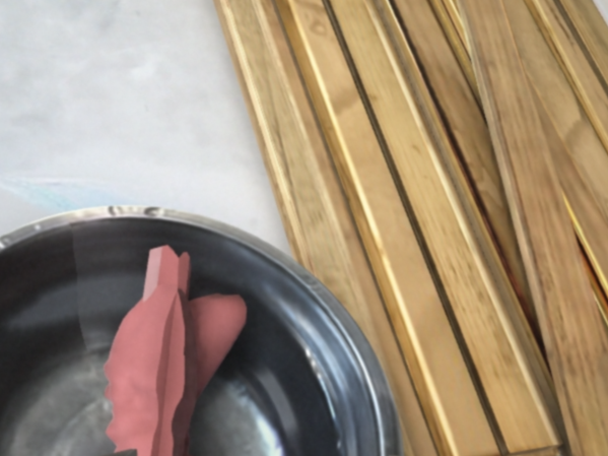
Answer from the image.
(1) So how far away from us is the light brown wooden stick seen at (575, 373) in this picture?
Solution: 40 centimetres
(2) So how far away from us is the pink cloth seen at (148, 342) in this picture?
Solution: 31 centimetres
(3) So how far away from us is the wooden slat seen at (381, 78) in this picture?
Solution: 52 centimetres
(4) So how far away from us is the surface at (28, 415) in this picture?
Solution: 34 centimetres
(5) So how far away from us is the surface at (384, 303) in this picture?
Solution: 42 centimetres
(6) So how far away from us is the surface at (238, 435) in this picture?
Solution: 37 centimetres
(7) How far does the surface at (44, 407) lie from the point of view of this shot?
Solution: 35 centimetres
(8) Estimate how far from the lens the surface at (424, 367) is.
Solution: 41 centimetres
